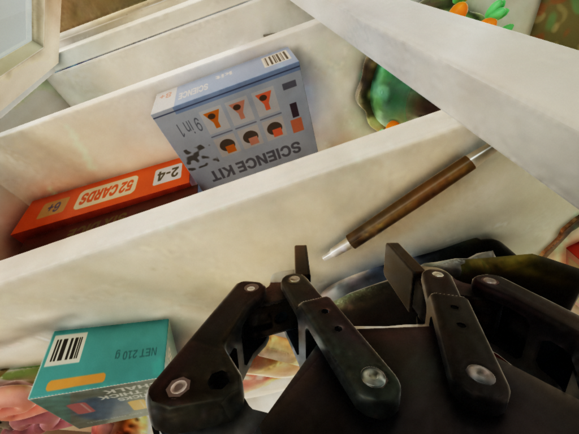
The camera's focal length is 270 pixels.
> How far left/right must the TCP travel to sit in line with the red game box at pixel (x=92, y=191)?
13.4 in to the left
> Should the jaws be shifted right to match up with the brown pen at pixel (x=447, y=179)? Yes or no?
yes
> What's the forward offset of the brown pen at pixel (x=447, y=179) from the fingertips along the tool axis?
0.6 in
> Say how the jaws should travel, in their own frame, to arrive at the point at (x=211, y=229).
3.2 in to the left, then 0.6 in up, then 0.3 in forward
> Compute the x-y correction (gripper frame, no approach) needed to point the gripper at the point at (x=457, y=187).
3.4 in to the right, then 1.4 in up
> How much more forward travel do the fingers need to be level with the red game box at pixel (x=92, y=191)?
10.4 in
> How far is the brown pen at pixel (x=447, y=179) from the tool's pointing line, up or down, in the wrist camera image?
1.8 in up
